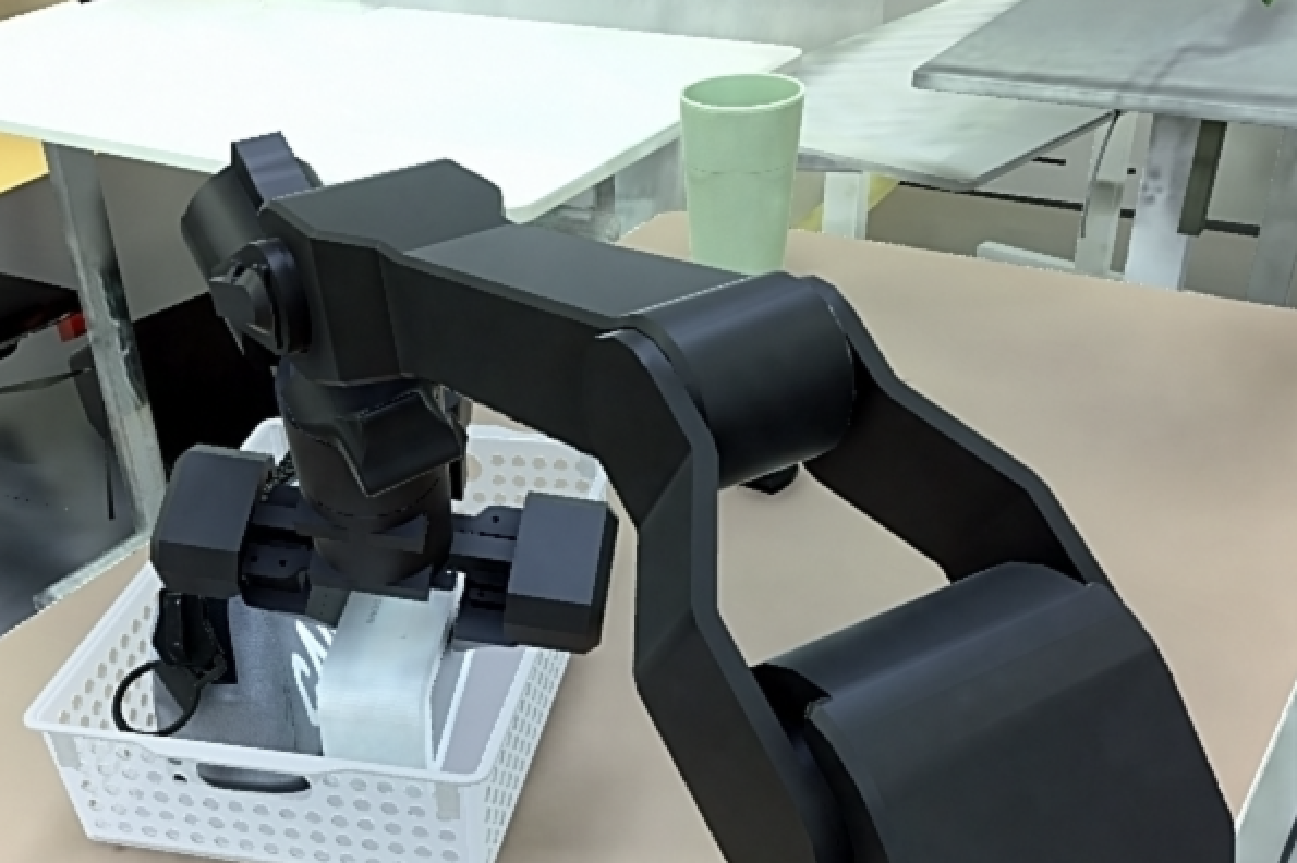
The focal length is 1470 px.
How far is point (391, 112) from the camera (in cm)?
164.7
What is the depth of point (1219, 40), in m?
1.856
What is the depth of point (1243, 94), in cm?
167.5
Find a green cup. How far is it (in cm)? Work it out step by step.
Location: (750, 184)
Endpoints: (684, 173), (795, 173)
Size in pixels = 795 − 684 = 111 px
Physical size ≈ 7.8 cm
Distance from the camera = focal length × physical size / size in pixels = 1470 × 7.8 / 111 = 103.3 cm
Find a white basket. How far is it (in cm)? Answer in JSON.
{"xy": [127, 792], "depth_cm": 65.2}
